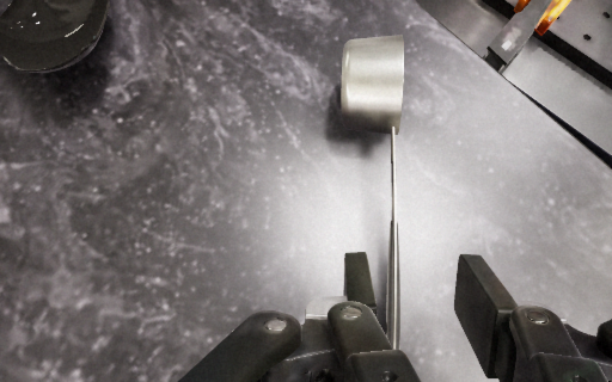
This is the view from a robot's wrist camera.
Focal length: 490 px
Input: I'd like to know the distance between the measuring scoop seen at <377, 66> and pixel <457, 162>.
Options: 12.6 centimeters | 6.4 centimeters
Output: 6.4 centimeters
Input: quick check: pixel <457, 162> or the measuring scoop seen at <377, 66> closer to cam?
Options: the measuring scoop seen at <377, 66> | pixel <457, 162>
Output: the measuring scoop seen at <377, 66>
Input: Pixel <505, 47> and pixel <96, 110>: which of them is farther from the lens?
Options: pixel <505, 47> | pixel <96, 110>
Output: pixel <505, 47>
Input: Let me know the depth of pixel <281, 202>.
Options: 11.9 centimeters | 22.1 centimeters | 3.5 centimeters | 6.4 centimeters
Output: 22.1 centimeters
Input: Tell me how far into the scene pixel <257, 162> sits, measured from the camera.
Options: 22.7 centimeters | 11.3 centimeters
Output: 22.7 centimeters
